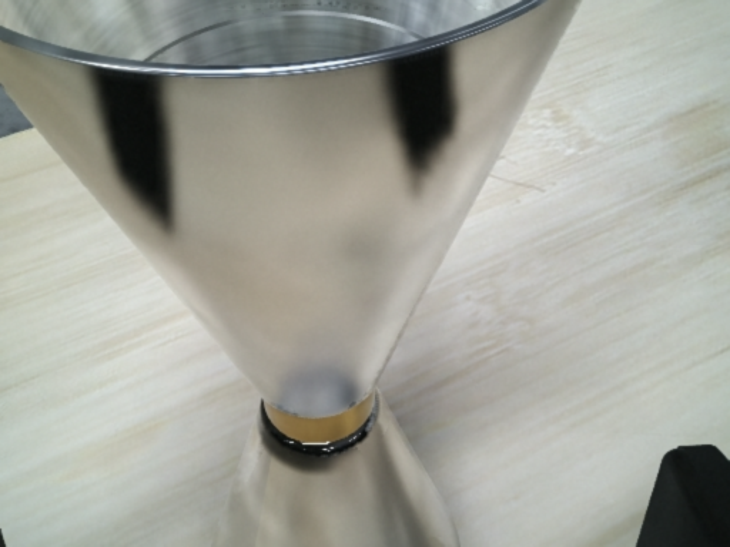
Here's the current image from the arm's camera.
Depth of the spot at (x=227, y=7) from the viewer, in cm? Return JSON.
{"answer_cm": 8.3}
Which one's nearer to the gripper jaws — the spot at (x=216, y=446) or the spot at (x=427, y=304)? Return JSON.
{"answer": "spot at (x=216, y=446)"}
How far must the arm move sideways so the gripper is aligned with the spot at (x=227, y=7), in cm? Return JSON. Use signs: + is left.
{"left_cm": 0.8}
